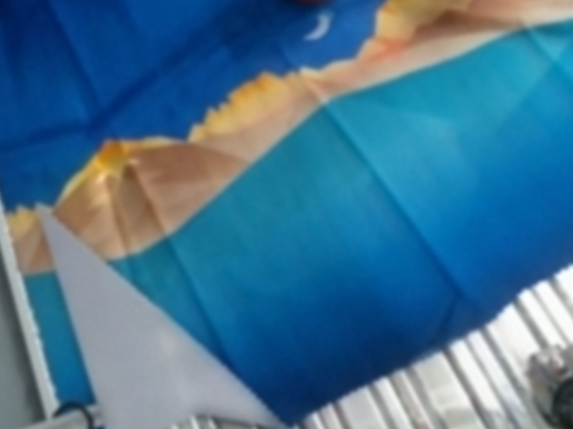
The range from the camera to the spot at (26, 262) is 58.3 cm.
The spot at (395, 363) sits 54.3 cm from the camera.
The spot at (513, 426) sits 53.2 cm from the camera.
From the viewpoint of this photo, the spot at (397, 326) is 55.0 cm away.
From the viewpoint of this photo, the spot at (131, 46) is 63.2 cm away.
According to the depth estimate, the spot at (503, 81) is 59.3 cm from the camera.
